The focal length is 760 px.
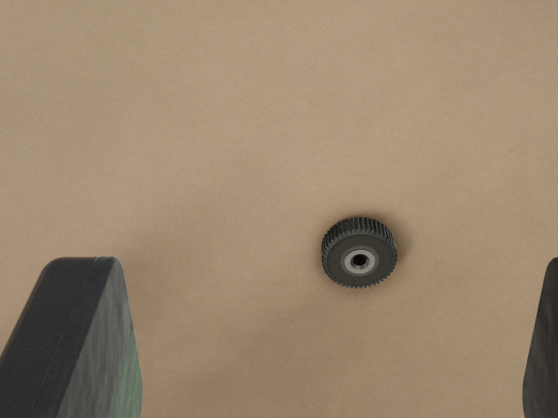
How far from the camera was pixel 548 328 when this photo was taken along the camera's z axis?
0.074 meters

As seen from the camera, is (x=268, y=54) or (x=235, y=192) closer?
(x=268, y=54)

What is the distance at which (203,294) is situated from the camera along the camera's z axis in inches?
8.81

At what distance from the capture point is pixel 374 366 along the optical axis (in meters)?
0.238

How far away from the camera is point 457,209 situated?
205mm

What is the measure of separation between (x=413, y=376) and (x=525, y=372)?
0.533ft

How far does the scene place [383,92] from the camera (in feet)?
0.614

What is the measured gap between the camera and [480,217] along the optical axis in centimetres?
20.6

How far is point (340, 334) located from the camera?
0.758 feet

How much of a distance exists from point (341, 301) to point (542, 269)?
0.059 m

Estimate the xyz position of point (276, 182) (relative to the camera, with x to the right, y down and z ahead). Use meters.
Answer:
(-0.001, -0.007, 0.202)

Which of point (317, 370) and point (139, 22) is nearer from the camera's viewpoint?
point (139, 22)

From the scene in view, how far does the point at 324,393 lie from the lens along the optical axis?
245mm

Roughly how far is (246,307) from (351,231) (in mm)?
45

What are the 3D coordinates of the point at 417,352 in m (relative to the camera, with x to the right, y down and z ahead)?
(0.043, 0.045, 0.234)

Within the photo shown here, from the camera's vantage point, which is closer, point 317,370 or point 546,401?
point 546,401

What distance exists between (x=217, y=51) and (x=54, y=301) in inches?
4.85
